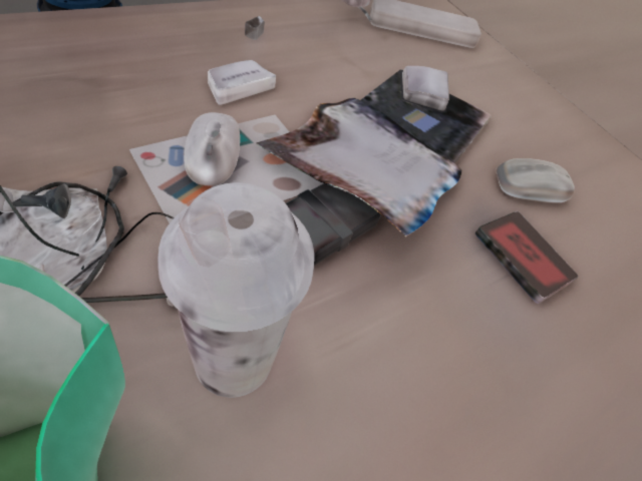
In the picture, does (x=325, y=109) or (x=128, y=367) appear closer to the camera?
(x=128, y=367)

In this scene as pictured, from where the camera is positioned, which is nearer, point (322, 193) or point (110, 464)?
point (110, 464)

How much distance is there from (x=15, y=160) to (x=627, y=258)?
79.7 cm

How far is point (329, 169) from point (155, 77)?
1.052ft

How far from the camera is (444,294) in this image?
482mm

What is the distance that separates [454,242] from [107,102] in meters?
0.506

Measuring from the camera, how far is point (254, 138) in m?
0.580

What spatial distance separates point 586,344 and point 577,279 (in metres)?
0.095

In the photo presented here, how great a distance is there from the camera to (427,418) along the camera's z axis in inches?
15.44

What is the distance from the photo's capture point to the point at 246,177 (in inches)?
20.95

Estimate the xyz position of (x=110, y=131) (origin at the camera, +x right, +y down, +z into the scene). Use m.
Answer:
(-0.274, -0.142, 0.540)

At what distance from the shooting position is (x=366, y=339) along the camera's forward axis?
0.430m

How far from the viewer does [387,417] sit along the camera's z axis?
386 mm

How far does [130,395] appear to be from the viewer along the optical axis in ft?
1.171

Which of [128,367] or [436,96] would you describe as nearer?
[128,367]

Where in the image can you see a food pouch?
[370,172]

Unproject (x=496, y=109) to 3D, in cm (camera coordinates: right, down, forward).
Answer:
(31.6, -23.7, 74.9)

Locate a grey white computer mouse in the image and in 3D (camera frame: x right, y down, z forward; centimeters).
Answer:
[534,171], at (30.6, -9.9, 59.6)

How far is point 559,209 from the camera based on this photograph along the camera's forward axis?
0.612 metres

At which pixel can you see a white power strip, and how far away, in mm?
(402, 11), 852 mm
